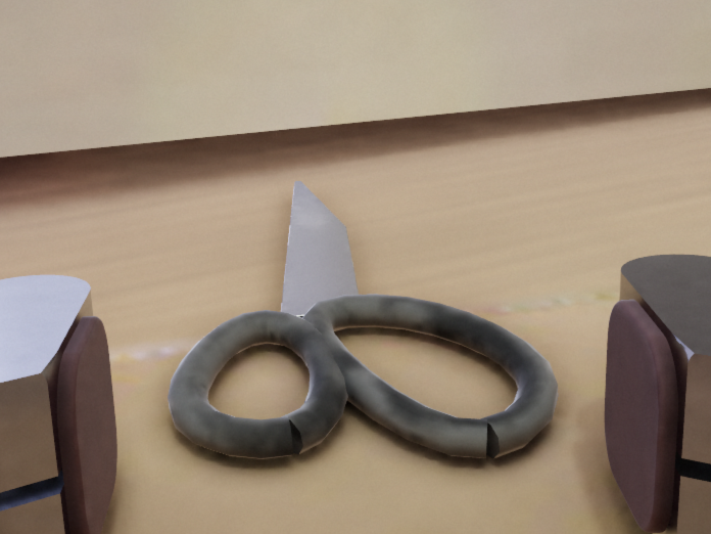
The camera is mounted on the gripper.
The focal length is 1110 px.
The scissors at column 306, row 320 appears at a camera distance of 8.9 inches.
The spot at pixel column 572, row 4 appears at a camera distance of 13.4 inches.
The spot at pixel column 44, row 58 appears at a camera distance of 11.4 inches.
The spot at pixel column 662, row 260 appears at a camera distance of 7.3 inches.
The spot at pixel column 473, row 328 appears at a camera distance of 8.8 inches.
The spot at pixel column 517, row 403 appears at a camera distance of 7.8 inches.
